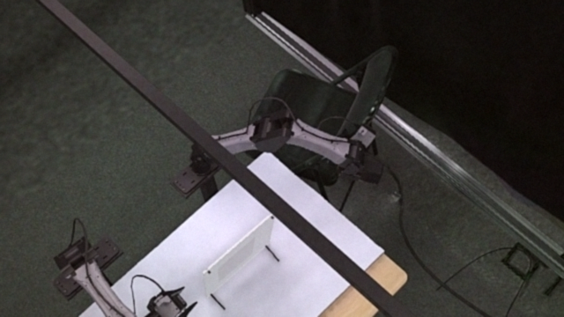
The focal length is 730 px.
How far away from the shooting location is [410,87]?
286.8cm

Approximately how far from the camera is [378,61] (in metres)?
2.380

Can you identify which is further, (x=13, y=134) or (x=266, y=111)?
(x=13, y=134)

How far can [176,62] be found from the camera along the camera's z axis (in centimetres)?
331.5

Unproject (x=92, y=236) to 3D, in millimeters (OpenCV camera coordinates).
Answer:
(-755, 312, 2912)

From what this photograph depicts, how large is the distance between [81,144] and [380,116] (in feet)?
4.211

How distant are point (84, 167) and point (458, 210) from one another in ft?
5.091

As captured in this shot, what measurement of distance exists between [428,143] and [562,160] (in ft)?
2.274

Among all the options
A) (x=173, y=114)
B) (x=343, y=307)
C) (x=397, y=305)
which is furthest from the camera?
(x=343, y=307)

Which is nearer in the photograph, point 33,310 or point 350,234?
point 350,234

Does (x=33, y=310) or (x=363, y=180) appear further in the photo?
(x=33, y=310)

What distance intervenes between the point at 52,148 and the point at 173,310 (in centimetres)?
156.9

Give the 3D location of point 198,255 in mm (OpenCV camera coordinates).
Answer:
(-247, 289, 2162)

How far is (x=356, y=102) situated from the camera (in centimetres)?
234.4

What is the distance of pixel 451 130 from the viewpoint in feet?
9.446

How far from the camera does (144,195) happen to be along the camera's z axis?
2.988 metres

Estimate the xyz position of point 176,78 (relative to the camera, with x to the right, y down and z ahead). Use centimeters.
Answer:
(-47.3, -35.8, 327.1)

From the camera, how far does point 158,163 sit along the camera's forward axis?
3060 mm

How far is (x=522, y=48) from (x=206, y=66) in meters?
1.496

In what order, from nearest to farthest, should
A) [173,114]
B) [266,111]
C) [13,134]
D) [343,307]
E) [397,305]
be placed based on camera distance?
[397,305] < [173,114] < [343,307] < [266,111] < [13,134]

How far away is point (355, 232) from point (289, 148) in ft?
1.645

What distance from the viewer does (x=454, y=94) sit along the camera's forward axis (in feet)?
8.747

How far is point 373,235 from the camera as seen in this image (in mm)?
2841
